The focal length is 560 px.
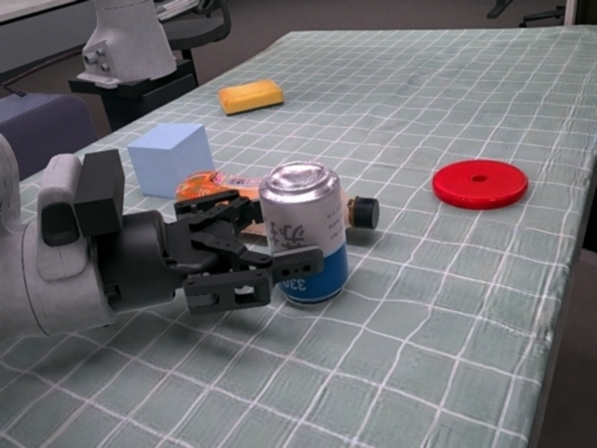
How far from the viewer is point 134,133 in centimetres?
90.1

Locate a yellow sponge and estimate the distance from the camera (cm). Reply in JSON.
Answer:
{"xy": [246, 94], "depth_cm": 91.3}

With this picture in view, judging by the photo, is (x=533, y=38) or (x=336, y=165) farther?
(x=533, y=38)

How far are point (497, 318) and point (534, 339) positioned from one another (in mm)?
30

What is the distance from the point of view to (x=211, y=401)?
39.9 centimetres

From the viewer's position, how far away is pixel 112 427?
392 millimetres

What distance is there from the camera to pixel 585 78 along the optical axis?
0.859 metres

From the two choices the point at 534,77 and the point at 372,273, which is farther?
the point at 534,77

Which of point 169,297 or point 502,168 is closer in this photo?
point 169,297

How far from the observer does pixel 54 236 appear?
381 millimetres

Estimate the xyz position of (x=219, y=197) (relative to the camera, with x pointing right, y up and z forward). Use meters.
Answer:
(-0.070, 0.024, 0.502)

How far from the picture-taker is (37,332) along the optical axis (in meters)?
0.407

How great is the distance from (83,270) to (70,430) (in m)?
0.113

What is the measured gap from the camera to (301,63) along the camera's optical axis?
1.146m

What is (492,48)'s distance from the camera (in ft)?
3.484

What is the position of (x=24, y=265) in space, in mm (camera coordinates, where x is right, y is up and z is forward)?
(-189, -29, 389)

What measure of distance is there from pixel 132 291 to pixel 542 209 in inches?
15.59

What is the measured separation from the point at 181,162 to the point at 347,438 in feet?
1.324

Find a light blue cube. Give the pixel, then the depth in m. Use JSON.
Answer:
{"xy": [159, 171], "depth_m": 0.667}

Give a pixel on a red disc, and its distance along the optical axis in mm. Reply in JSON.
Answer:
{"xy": [454, 181], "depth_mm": 602}
